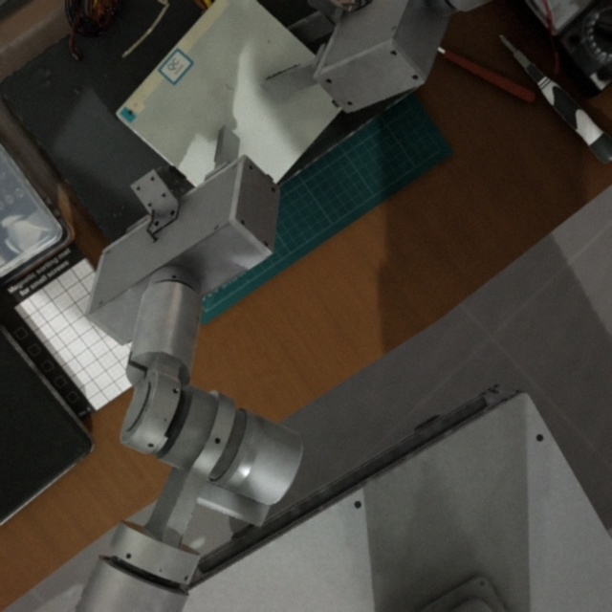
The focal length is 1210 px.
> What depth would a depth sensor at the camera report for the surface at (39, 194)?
45.1 in
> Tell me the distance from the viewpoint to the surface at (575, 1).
46.6 in
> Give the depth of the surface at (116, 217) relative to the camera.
45.7 in
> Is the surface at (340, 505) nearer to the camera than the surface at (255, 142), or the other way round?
the surface at (255, 142)
